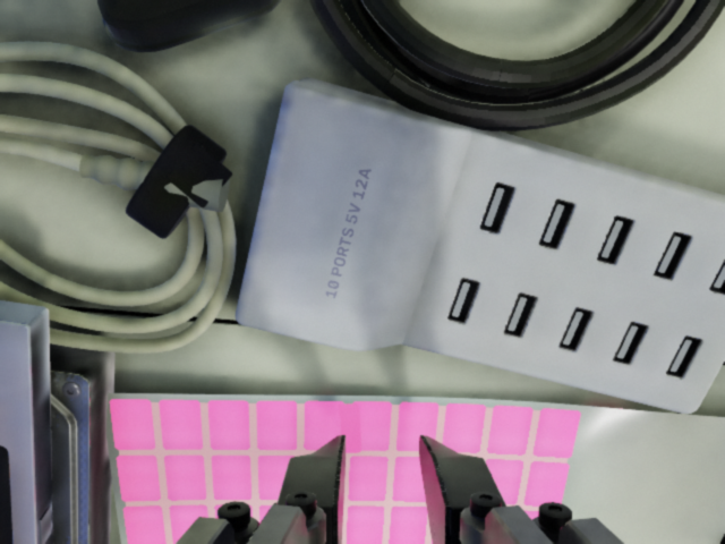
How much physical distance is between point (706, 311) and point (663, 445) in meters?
0.058

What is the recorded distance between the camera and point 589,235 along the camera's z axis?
0.156 meters

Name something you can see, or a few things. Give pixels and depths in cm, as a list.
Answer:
- black power cord [503, 91]: 15.8 cm
- pink label [348, 416]: 19.7 cm
- white coiled cable [173, 193]: 15.7 cm
- white usb charging hub [606, 262]: 15.9 cm

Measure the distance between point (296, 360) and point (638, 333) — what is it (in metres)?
0.101

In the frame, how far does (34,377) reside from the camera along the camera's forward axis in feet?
0.532

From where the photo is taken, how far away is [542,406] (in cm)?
19.6

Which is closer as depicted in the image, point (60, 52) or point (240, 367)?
point (60, 52)

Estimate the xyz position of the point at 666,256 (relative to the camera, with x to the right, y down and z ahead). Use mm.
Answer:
(79, -4, 158)

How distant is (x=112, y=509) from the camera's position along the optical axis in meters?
0.216

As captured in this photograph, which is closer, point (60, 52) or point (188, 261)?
point (60, 52)

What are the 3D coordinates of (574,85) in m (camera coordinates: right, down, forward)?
(0.054, -0.048, 0.157)

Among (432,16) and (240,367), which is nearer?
(432,16)

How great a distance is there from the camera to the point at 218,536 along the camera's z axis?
10.3 cm

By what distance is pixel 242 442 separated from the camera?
19.9cm

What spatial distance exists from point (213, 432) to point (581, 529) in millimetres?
126

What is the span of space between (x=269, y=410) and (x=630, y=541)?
0.136 metres

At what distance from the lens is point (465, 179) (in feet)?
0.494

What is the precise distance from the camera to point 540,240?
15.7 cm
